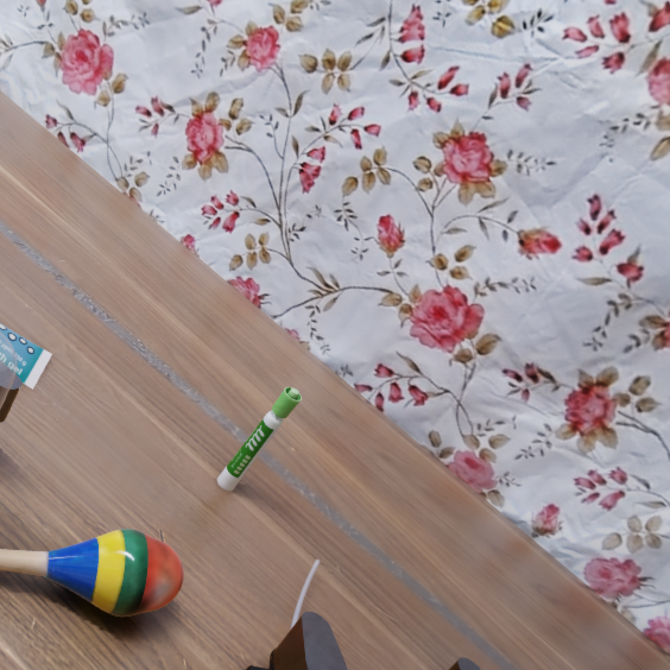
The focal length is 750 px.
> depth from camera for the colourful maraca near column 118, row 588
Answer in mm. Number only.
462
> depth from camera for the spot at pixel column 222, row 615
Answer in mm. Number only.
552
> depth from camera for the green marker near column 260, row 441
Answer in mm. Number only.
651
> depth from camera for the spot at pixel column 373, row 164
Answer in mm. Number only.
954
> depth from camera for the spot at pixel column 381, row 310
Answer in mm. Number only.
976
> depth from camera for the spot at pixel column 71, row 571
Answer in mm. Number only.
461
